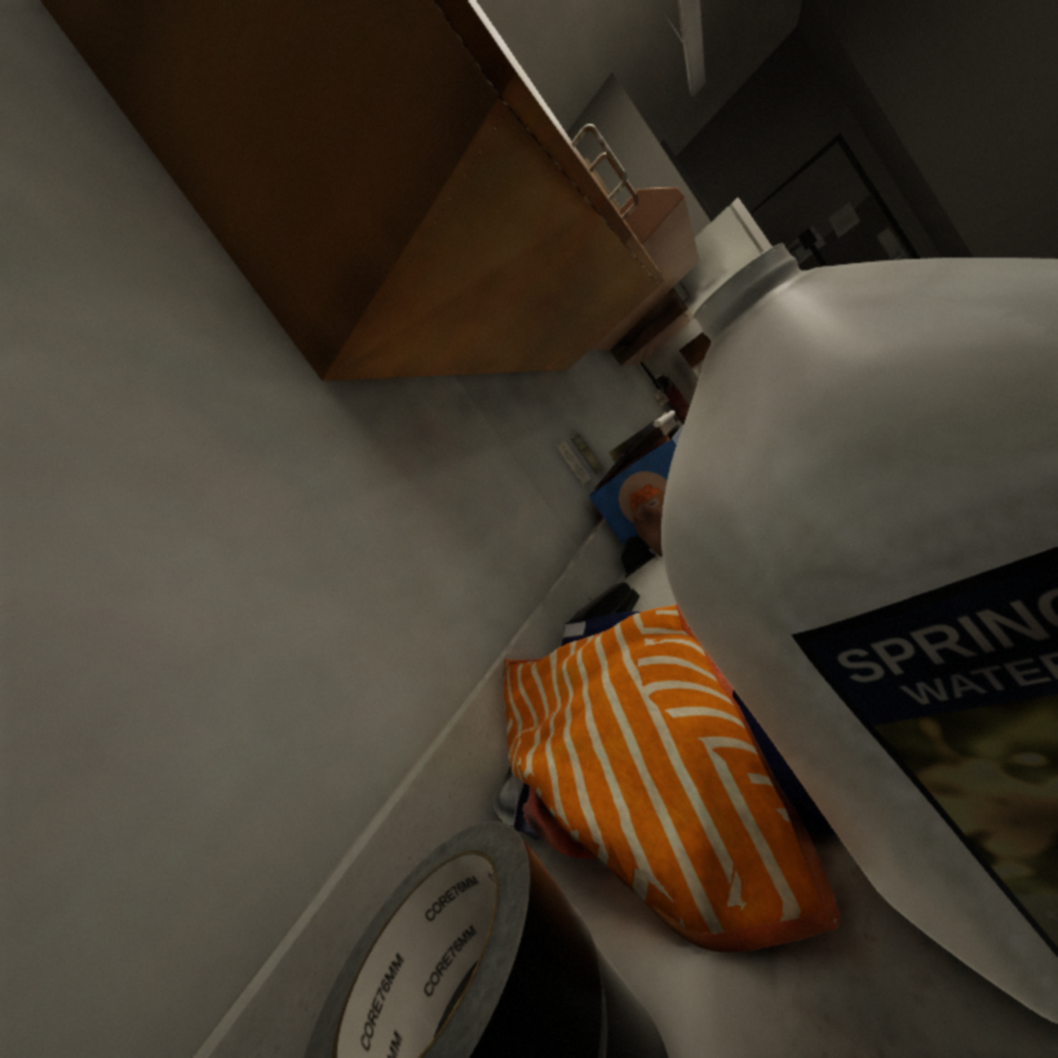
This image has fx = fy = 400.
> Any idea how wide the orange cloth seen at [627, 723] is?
121 mm
